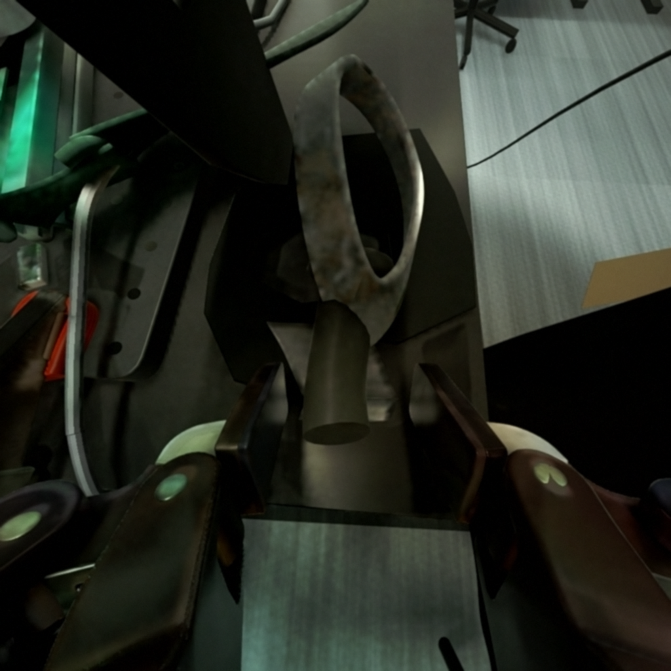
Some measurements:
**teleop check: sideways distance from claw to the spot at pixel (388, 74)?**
Right by 1.3 inches

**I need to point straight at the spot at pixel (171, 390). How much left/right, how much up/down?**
Left by 3.1 inches, down by 0.7 inches

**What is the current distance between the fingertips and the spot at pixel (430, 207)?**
Roughly 4.4 inches

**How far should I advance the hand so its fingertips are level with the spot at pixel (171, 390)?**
Roughly 0.7 inches

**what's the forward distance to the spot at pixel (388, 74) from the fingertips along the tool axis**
Roughly 6.3 inches

